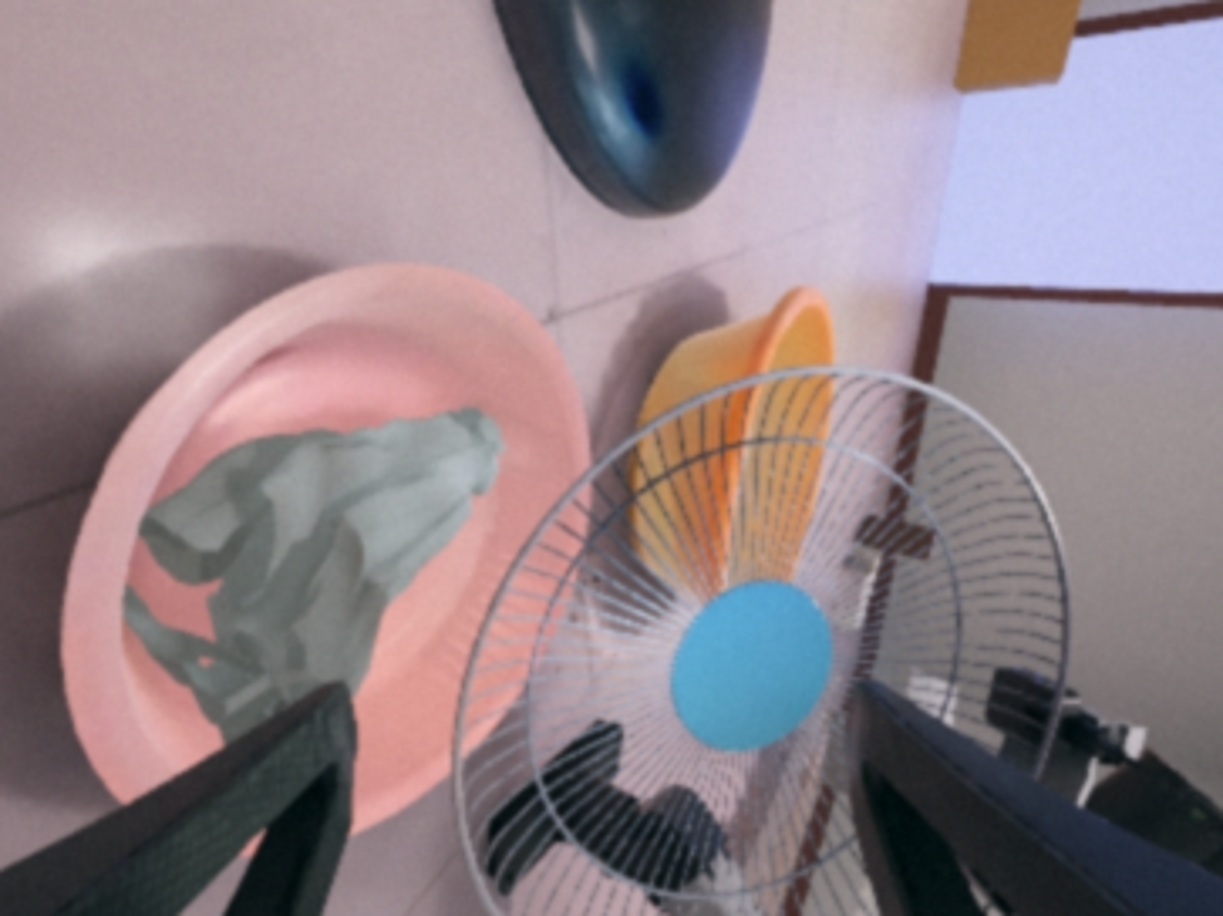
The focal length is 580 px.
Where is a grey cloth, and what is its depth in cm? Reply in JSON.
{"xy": [331, 557], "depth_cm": 24.7}
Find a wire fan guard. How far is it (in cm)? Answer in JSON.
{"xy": [742, 655], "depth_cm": 33.2}
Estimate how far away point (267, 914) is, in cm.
7.6
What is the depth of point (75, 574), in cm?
16.6
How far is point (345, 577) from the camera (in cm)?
25.3
